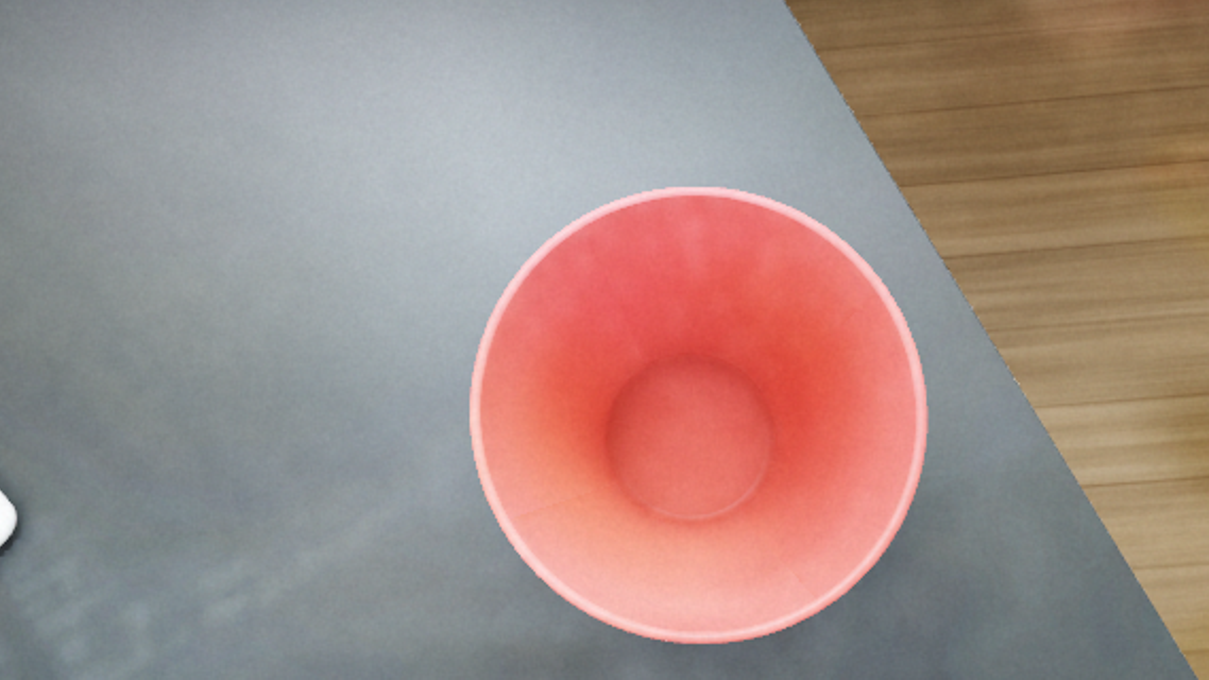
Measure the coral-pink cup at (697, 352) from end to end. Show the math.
Physical size: about 7.8 cm
Edge pixels: (697, 187), (697, 643)
Size in pixels = 643 - 187 = 456 px
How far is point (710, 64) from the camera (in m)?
0.296
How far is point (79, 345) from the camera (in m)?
0.289
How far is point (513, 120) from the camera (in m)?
0.296
